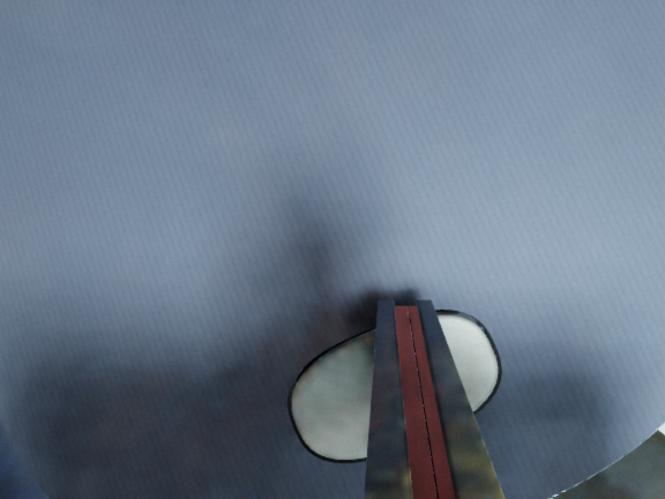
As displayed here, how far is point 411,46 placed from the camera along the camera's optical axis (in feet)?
0.30

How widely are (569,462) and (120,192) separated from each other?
0.454 ft

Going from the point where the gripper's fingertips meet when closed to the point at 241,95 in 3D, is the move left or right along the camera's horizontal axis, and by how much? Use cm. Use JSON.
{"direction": "left", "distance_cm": 4.2}

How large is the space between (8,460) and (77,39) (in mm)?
831

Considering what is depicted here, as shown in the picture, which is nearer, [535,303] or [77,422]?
[535,303]

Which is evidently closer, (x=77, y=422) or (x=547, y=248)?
(x=547, y=248)

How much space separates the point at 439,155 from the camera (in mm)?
89

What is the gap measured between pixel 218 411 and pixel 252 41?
101 mm

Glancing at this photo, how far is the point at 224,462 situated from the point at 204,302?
42mm

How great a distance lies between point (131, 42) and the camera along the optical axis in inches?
4.29

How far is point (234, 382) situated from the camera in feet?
0.31

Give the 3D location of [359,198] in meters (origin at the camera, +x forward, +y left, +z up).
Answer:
(0.091, -0.008, 0.013)

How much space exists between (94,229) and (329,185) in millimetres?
68

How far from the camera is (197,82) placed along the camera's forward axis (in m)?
0.10

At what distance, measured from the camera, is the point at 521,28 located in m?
0.09

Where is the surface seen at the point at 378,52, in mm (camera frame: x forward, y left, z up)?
(94, -13, 54)

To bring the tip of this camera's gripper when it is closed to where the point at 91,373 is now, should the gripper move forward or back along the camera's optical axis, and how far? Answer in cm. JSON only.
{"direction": "forward", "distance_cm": 2.1}

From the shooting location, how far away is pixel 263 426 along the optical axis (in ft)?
0.30

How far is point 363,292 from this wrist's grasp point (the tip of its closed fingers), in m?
0.02

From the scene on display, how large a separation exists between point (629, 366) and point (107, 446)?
0.14 metres

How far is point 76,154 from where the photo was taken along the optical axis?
110mm

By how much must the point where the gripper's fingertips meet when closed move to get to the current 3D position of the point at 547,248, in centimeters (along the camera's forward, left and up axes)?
(0.0, -3.7, 2.2)

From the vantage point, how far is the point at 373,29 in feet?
0.31

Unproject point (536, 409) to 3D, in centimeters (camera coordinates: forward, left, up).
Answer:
(8.2, -5.1, -4.0)

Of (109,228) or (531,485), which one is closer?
(531,485)
